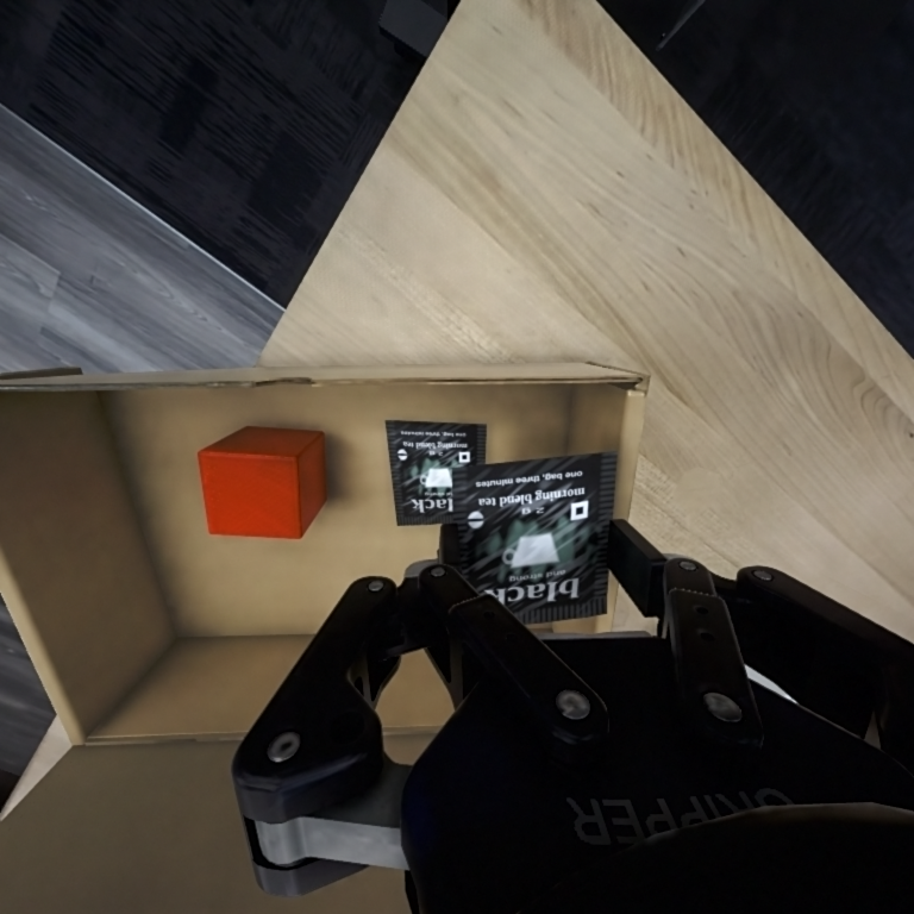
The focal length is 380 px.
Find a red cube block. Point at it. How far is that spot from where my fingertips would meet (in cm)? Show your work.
Where the fingertips would meet: pixel (530, 537), depth ≈ 16.7 cm
Red cube block: pixel (255, 488), depth ≈ 20.3 cm
Ahead = object depth - fingertip depth = 20.3 - 16.7 = 3.6 cm
Right of the fingertips ≈ -14.1 cm
Down from the fingertips ≈ -1.8 cm
Straight-line distance = √(ahead² + right² + down²) = √(3.6² + (-14.1)² + (-1.8)²) = 14.7 cm
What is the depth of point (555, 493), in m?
0.153
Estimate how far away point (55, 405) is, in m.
0.213
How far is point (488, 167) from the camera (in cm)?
20.5
